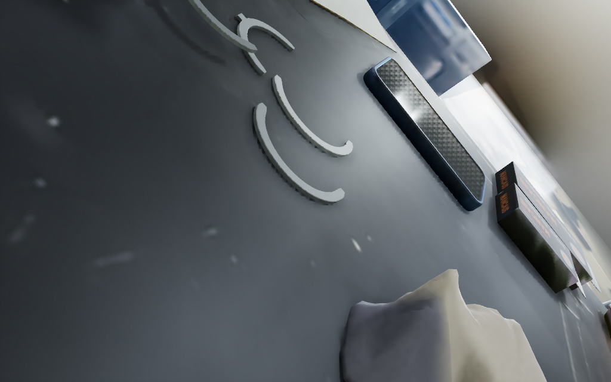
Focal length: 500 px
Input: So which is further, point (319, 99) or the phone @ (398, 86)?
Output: Seen from the camera, of point (319, 99) and the phone @ (398, 86) the further one is the phone @ (398, 86).
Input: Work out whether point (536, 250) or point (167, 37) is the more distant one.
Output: Of the two, point (536, 250) and point (167, 37), the farther is point (536, 250).
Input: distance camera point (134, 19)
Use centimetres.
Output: The camera sees point (134, 19) at a depth of 24 cm.
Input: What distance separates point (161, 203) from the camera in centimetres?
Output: Measured from the camera, point (161, 203) is 18 cm away.
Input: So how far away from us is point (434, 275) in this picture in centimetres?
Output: Point (434, 275) appears at a camera distance of 32 cm.
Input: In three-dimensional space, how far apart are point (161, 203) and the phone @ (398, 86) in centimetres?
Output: The estimated distance from the phone @ (398, 86) to point (161, 203) is 33 cm.
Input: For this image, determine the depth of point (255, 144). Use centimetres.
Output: Point (255, 144) has a depth from the camera of 25 cm.
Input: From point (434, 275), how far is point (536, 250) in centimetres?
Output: Taking depth into account, point (434, 275) and point (536, 250) are 21 cm apart.
